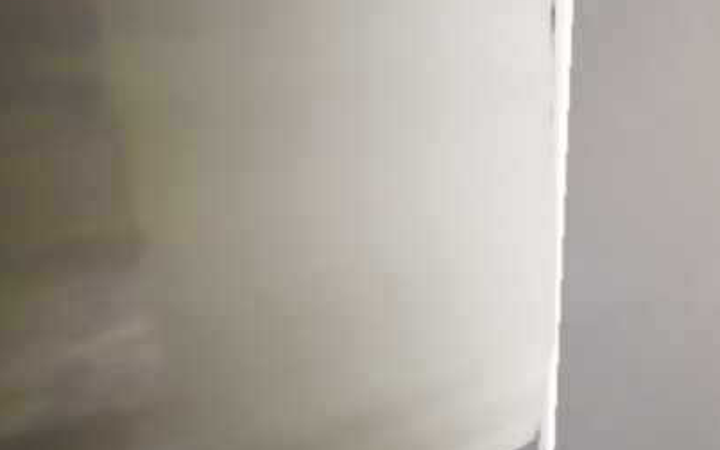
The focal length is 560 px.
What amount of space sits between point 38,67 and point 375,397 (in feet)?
1.735

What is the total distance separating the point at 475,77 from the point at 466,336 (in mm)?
384

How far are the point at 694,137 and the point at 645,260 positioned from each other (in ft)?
1.450

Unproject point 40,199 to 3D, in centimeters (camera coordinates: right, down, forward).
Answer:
(-27.9, -2.3, 53.8)

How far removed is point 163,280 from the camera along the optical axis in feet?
1.951

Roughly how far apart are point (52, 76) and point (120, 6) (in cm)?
8.9

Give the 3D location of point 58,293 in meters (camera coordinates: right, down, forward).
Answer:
(-0.269, 0.062, 0.548)

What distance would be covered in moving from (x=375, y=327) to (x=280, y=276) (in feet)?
0.519

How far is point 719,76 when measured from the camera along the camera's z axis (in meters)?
1.510

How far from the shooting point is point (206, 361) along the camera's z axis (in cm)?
63.0

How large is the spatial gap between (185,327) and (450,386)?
410 millimetres

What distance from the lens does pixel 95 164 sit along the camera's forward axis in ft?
1.833

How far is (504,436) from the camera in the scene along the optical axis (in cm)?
96.3

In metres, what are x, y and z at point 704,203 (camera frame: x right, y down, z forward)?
(1.066, -0.065, 1.598)

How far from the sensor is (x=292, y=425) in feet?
2.276

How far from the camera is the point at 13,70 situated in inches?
20.26

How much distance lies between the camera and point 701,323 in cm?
166.0

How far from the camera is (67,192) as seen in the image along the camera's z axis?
1.798 feet
